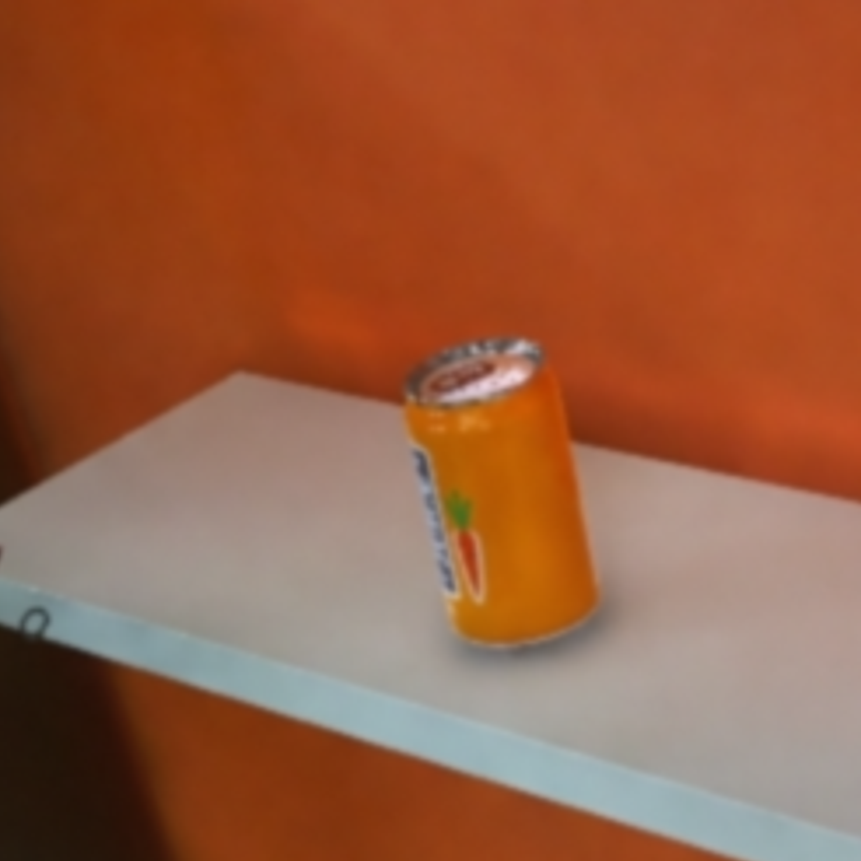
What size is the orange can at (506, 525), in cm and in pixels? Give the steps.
Physical size ~ 11.5 cm
Endpoints: (469, 343), (532, 646)
Apparent size = sqrt((532 - 469)**2 + (646 - 343)**2) = 309 px
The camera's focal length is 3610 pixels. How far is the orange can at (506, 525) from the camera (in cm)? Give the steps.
Depth = focal length * physical size / apparent size = 3610 * 11.5 / 309 = 134.4 cm
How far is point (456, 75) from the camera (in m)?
1.429
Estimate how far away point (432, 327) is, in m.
1.533
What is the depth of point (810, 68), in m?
1.273
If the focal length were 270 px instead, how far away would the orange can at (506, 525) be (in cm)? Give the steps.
Depth = focal length * physical size / apparent size = 270 * 11.5 / 309 = 10.0 cm
